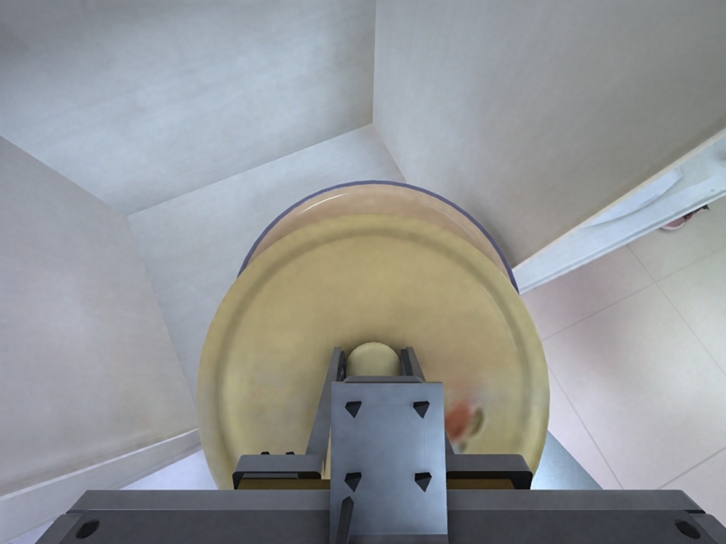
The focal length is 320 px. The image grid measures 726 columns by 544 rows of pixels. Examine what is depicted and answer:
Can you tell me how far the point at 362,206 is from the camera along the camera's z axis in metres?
0.30

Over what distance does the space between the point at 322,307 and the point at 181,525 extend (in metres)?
0.14

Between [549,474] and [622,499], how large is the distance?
0.86m

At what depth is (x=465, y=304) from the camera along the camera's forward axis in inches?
8.41

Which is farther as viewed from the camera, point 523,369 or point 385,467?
point 523,369

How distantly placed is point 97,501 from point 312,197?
0.775 feet

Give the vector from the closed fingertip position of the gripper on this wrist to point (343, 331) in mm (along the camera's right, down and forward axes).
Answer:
(-18, -15, 18)

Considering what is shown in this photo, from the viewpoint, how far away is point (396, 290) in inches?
8.37

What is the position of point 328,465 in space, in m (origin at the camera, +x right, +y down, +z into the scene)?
(-0.013, 0.071, 0.117)

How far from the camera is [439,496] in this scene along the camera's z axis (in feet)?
0.24

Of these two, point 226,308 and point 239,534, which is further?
point 226,308

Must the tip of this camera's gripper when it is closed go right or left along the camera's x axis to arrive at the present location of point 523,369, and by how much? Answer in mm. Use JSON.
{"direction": "right", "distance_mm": 99}

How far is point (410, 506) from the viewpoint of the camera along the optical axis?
0.244ft

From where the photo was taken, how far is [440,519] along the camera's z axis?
7.4 centimetres

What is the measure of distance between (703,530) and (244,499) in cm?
11.3

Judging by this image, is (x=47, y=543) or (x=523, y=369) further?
(x=523, y=369)

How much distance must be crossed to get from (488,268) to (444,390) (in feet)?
0.30

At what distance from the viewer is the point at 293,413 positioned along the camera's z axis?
7.52 inches

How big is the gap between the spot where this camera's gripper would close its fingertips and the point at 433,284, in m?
0.07

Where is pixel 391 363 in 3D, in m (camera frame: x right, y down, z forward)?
(0.015, 0.051, 0.177)

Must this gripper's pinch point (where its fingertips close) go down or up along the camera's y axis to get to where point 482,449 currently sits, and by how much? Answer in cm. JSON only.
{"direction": "down", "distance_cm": 5.3}

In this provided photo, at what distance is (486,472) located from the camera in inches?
3.78

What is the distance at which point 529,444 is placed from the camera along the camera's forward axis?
7.72 inches

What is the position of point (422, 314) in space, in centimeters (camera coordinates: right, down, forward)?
(3.9, 2.7, 20.7)
